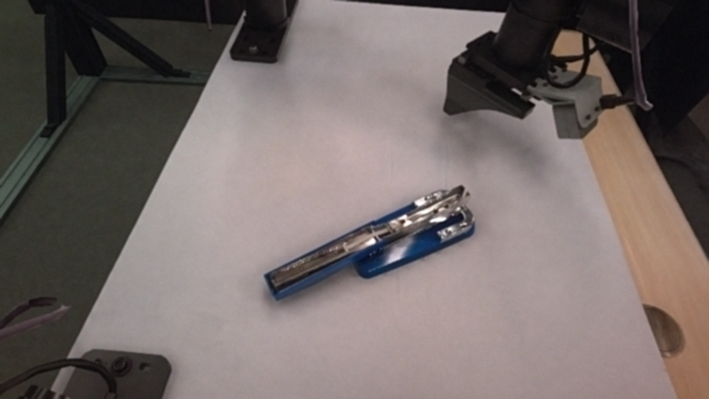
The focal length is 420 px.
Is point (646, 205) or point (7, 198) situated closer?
point (646, 205)

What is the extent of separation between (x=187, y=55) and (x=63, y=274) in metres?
1.020

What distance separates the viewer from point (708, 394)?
0.365m

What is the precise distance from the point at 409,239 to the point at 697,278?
12.07 inches

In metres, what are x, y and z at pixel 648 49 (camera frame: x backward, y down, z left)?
(-1.421, -0.505, -0.990)

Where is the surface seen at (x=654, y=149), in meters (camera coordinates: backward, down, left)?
(-1.500, -0.179, -1.068)

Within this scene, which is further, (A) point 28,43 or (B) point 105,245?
(A) point 28,43

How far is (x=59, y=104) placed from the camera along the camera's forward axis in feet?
4.623

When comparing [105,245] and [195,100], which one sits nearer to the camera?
[105,245]

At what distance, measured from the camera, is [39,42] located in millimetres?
1752

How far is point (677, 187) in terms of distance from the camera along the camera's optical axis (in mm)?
1385

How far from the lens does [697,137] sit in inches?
61.10

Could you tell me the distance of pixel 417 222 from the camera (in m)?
0.410

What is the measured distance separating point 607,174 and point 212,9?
5.797 feet

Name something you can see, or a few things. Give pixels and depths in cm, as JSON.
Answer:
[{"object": "blue stapler", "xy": [400, 236], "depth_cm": 40.2}]

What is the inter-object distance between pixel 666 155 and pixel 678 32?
42.0 cm

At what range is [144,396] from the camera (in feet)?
1.032

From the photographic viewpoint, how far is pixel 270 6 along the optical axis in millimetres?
618
